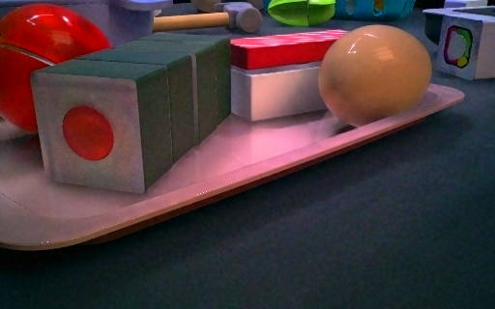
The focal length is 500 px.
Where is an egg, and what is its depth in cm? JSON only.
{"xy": [362, 85], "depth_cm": 19.6}
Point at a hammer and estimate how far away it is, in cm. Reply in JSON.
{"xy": [251, 15], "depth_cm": 50.1}
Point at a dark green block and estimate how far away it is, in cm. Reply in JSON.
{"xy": [78, 116], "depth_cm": 15.5}
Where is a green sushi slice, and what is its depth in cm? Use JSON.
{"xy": [180, 77], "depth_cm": 17.6}
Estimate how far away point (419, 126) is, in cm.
23.4
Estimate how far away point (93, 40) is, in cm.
19.3
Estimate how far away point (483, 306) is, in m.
0.113
